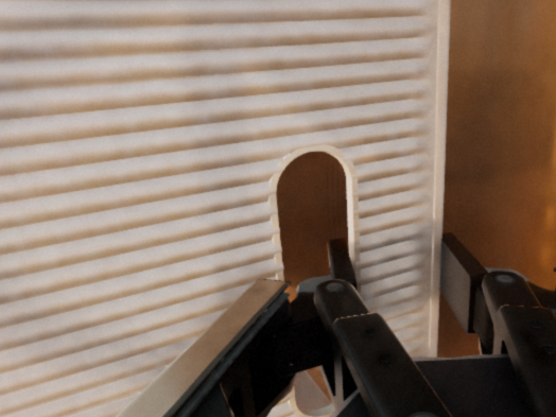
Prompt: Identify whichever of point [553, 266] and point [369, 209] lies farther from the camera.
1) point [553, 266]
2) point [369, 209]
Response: 1

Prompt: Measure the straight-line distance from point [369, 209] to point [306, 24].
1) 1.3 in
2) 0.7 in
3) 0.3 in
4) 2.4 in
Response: 4

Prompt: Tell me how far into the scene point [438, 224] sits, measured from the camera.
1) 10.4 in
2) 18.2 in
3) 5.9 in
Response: 3

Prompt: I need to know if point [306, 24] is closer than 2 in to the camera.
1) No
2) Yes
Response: 1

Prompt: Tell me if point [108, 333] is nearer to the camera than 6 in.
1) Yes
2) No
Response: 1

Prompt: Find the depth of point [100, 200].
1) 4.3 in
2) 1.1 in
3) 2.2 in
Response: 1

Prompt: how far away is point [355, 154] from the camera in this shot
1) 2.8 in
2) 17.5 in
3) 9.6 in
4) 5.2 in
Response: 4

